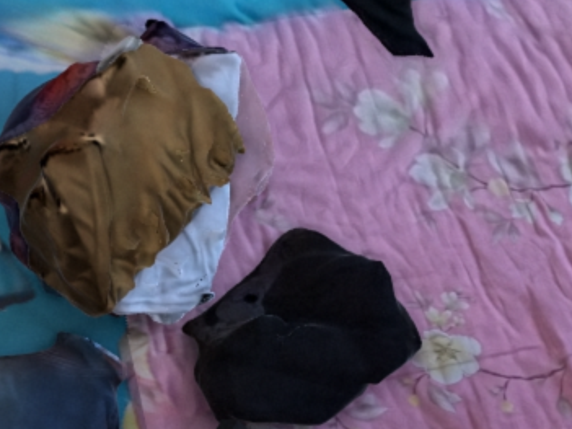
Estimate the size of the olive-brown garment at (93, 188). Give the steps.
Actual span ≈ 27.4 cm
Opposite edges: (27, 255), (198, 84)
Apparent span = sqrt((198 - 27)^2 + (255 - 84)^2) = 242 px
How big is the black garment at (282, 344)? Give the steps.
Actual span ≈ 27.3 cm
Opposite edges: (207, 400), (386, 268)
Apparent span = sqrt((386 - 207)^2 + (400 - 268)^2) = 222 px
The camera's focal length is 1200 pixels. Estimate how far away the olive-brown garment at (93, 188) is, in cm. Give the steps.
Depth = focal length * actual span / apparent span = 1200 * 27.4 / 242 = 135.9 cm
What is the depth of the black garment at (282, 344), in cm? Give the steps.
Depth = focal length * actual span / apparent span = 1200 * 27.3 / 222 = 147.6 cm
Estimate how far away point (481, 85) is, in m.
1.65
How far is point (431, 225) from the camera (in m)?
1.55
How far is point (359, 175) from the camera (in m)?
1.57
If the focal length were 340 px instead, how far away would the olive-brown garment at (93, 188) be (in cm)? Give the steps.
Depth = focal length * actual span / apparent span = 340 * 27.4 / 242 = 38.5 cm
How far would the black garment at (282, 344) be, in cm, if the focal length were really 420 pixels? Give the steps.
Depth = focal length * actual span / apparent span = 420 * 27.3 / 222 = 51.6 cm
